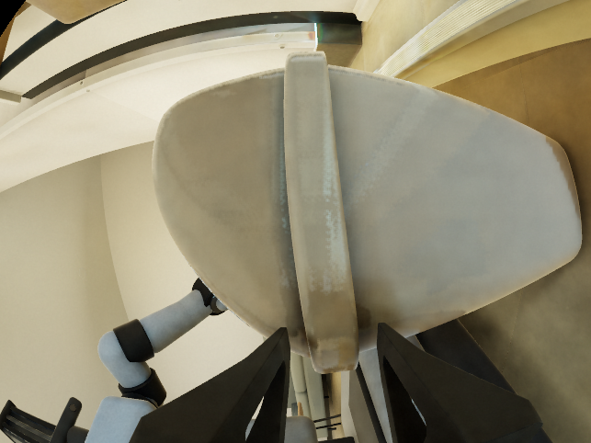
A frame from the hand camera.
How far ahead of the fingertips, along the approach axis, is pixel [336, 131]?
A) 38mm
B) 79mm
C) 55mm
D) 26mm

A

Hey, is pixel [476, 183] within 190mm of your fingertips right now?
A) Yes
B) No

A

Shift the hand to face pixel [336, 131]: how much over and up or down?
A) 3mm right; 84mm down
B) 3mm right; 84mm up

B

